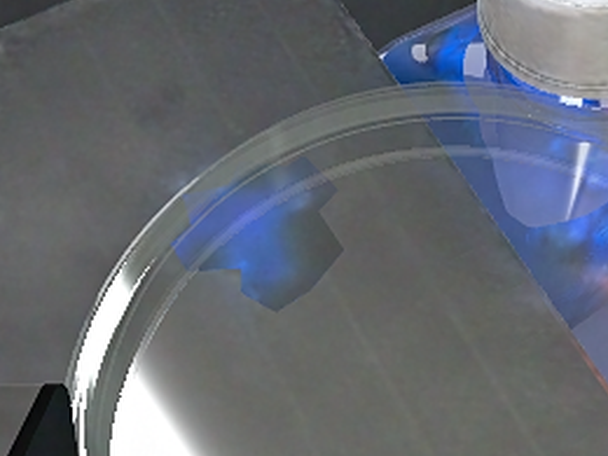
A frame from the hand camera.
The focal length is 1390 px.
Prompt: Answer this for the image: point (61, 363) closer to the camera than point (92, 10)? True or false?
Response: True.

Prompt: From this vantage point, how far off is point (323, 5)? Say it as you would aloud.
Response: Twenty-seven centimetres.

Prompt: distance camera point (146, 76)
Say it as you would aloud.
Response: Twenty-seven centimetres.

Prompt: In three-dimensional space, how far apart are point (92, 10) and point (146, 76)? Say it as you would aloud.
Response: Two centimetres.

Prompt: distance from camera to point (185, 129)? Say it as you would aloud.
Response: Twenty-six centimetres.

